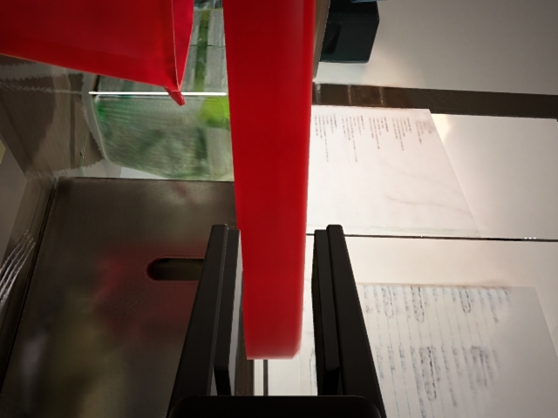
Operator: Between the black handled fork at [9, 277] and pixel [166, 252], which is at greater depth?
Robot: pixel [166, 252]
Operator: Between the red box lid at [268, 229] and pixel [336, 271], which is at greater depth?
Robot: the red box lid at [268, 229]
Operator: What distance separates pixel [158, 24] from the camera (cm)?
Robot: 25.5 cm
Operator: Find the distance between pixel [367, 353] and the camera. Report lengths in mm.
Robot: 106 mm
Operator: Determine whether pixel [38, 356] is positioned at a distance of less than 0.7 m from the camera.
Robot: yes
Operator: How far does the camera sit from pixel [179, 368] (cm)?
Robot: 10.4 cm
